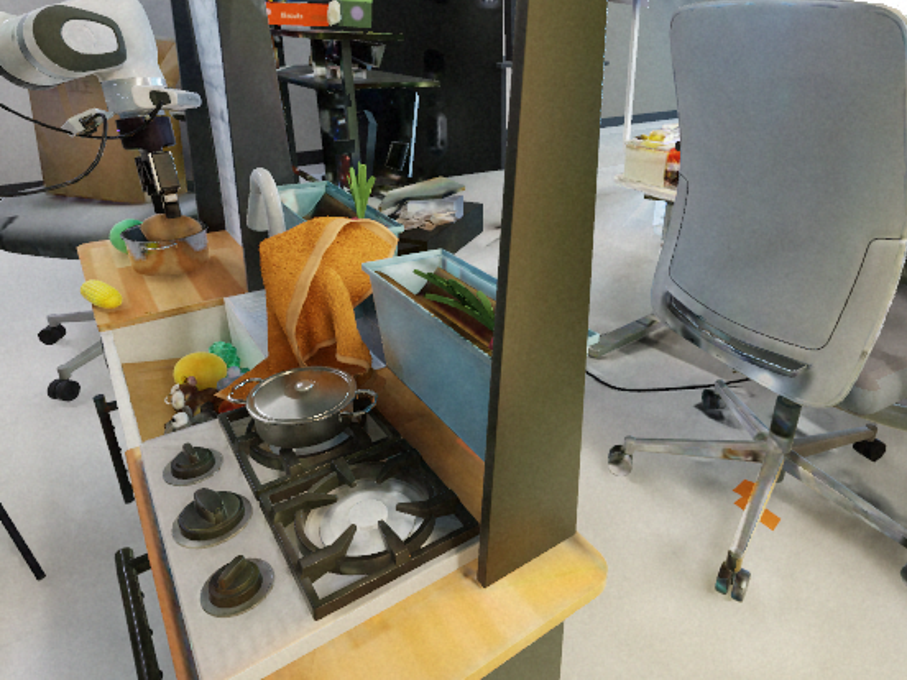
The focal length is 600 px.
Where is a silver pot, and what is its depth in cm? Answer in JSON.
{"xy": [299, 432], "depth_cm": 54.6}
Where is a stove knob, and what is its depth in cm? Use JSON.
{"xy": [206, 523], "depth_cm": 48.2}
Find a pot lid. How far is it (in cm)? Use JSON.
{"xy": [303, 398], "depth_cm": 56.4}
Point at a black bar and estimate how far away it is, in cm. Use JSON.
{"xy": [127, 572], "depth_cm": 53.7}
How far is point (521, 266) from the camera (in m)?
0.375
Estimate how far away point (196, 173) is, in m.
1.155
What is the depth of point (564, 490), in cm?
48.4
